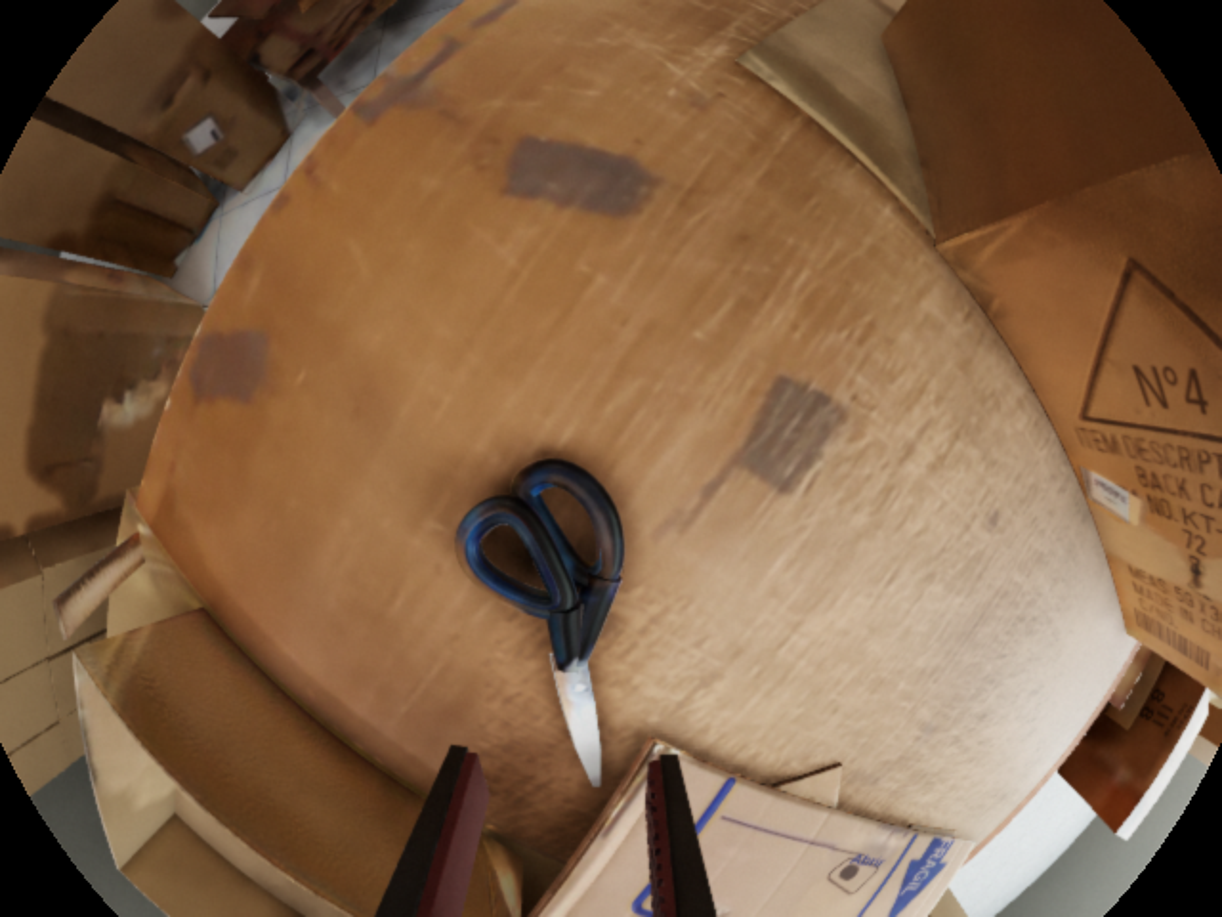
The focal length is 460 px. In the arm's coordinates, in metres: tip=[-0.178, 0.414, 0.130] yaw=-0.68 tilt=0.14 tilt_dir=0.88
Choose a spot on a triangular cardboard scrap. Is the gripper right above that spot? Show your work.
Triangular cardboard scrap: pixel (821, 789)
Where the gripper would land: (582, 628)
Gap right in the image ≈ 0.150 m
Gap up in the image ≈ -0.141 m
Image right, in the arm's axes = (cos(yaw), sin(yaw)) = (cos(-0.68), sin(-0.68)) = (0.778, -0.629)
Image up, in the arm's axes = (-sin(yaw), cos(yaw)) = (0.629, 0.778)
Move = gap right × image right + gap up × image up = 0.150 × (0.778, -0.629) + (-0.141) × (0.629, 0.778) = (0.028, -0.204) m
Goal = tip + move = (-0.178, 0.414) + (0.028, -0.204) = (-0.150, 0.210) m
Length of the move = √(0.028² + (-0.204)²) = 0.206 m
Lined up (within 0.02 m)? 0.206 ≥ 0.02, so no
